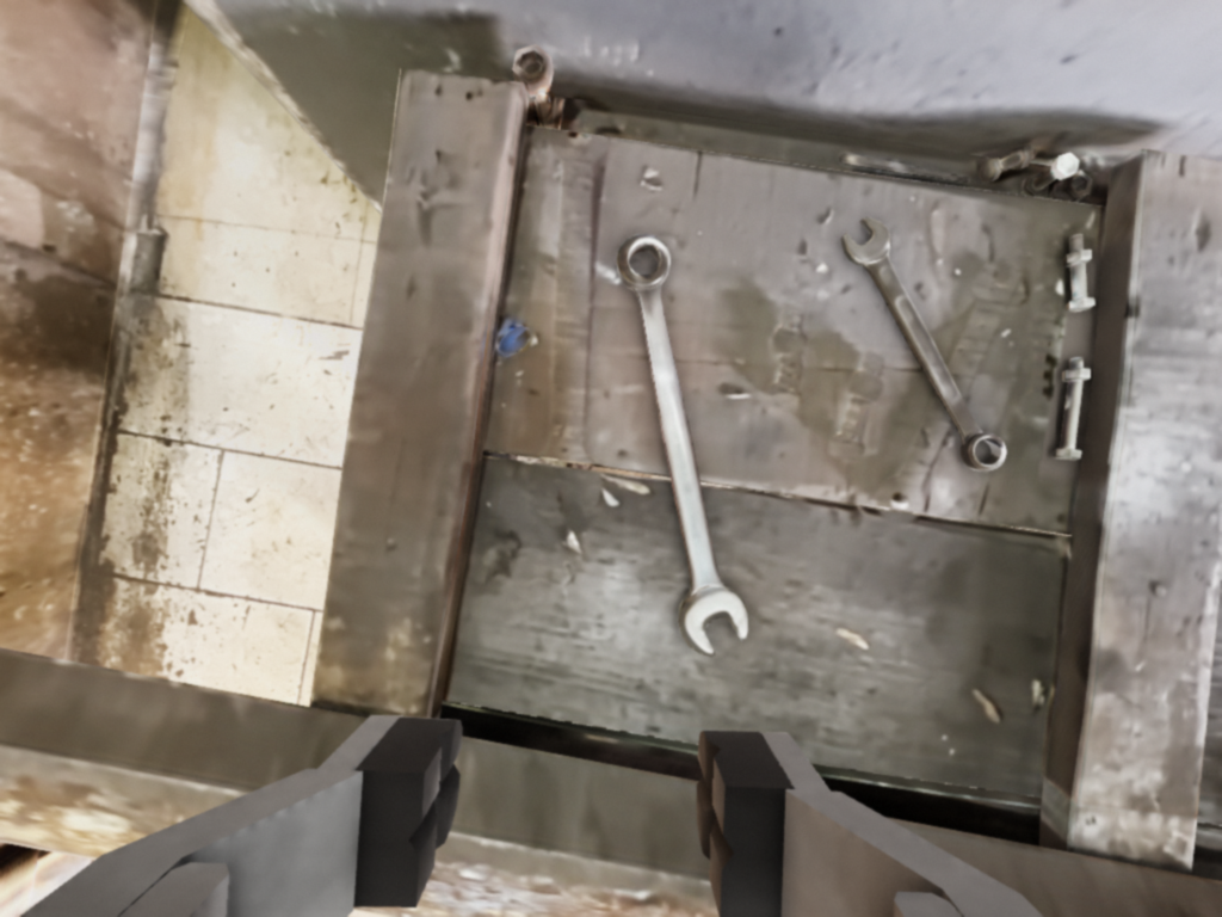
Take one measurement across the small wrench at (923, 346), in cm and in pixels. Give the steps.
True size ≈ 15.4 cm
Edge pixels: (866, 242), (990, 470)
Size in pixels = √((990 - 866)² + (470 - 242)²) = 260 px
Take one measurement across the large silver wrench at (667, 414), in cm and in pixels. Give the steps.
True size ≈ 22.8 cm
Edge pixels: (629, 237), (713, 619)
Size in pixels = √((713 - 629)² + (619 - 237)²) = 391 px
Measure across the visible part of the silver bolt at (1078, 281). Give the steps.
True size ≈ 4.6 cm
Edge pixels: (1076, 234), (1080, 310)
Size in pixels = √((1080 - 1076)² + (310 - 234)²) = 76 px
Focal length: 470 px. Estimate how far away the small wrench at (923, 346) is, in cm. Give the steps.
Depth = focal length × true size / size in pixels = 470 × 15.4 / 260 = 27.8 cm
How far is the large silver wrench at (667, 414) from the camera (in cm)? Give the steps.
Depth = focal length × true size / size in pixels = 470 × 22.8 / 391 = 27.4 cm
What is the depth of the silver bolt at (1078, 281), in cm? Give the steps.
Depth = focal length × true size / size in pixels = 470 × 4.6 / 76 = 28.4 cm
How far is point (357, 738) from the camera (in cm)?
7.0
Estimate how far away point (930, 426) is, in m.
0.28
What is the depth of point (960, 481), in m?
0.28
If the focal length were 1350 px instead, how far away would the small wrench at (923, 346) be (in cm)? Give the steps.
Depth = focal length × true size / size in pixels = 1350 × 15.4 / 260 = 80.0 cm
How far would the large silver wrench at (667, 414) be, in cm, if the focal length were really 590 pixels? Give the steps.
Depth = focal length × true size / size in pixels = 590 × 22.8 / 391 = 34.4 cm
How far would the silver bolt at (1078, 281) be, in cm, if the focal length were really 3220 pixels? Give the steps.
Depth = focal length × true size / size in pixels = 3220 × 4.6 / 76 = 194.9 cm
